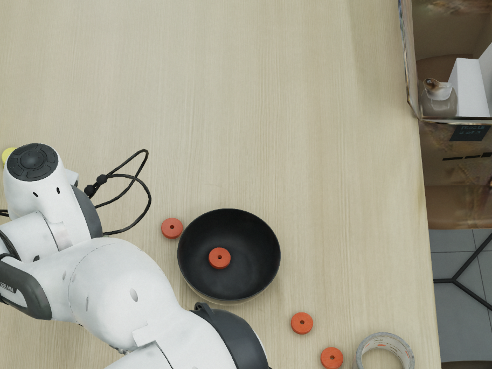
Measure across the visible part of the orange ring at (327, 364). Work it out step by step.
Actual span ≈ 3.8 cm
Opposite edges: (320, 357), (343, 357)
Apparent span = 343 − 320 = 23 px
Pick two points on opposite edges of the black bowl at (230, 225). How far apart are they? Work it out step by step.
Actual span ≈ 17.1 cm
Opposite edges: (177, 256), (280, 256)
Apparent span = 280 − 177 = 103 px
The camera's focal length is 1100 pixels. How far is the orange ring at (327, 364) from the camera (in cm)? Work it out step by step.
Distance from the camera = focal length × actual span ÷ apparent span = 1100 × 3.8 ÷ 23 = 181.7 cm
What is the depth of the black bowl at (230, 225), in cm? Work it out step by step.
Distance from the camera = focal length × actual span ÷ apparent span = 1100 × 17.1 ÷ 103 = 182.6 cm
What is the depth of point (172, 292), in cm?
120.7
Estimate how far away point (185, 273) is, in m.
1.82
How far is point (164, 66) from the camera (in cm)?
207.7
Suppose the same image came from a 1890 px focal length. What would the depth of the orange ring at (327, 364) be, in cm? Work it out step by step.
Distance from the camera = focal length × actual span ÷ apparent span = 1890 × 3.8 ÷ 23 = 312.3 cm
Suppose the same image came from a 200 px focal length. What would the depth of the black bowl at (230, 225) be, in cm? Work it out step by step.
Distance from the camera = focal length × actual span ÷ apparent span = 200 × 17.1 ÷ 103 = 33.2 cm
